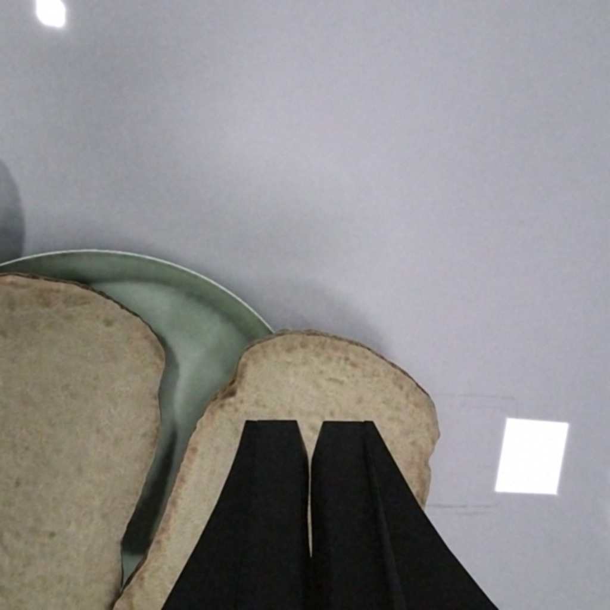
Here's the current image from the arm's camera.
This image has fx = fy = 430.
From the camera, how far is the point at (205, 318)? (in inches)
It's roughly 7.7 in from the lens.

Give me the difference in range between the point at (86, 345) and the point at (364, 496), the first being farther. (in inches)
Approximately 3.2 in.

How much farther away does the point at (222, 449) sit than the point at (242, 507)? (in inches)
Around 3.5 in, I think.

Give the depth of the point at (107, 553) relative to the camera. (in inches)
Depth: 6.7 in.

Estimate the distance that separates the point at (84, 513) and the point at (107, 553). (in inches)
roughly 0.8 in

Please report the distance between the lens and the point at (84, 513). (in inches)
It's about 6.5 in away.

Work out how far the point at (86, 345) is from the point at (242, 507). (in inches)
roughly 4.2 in

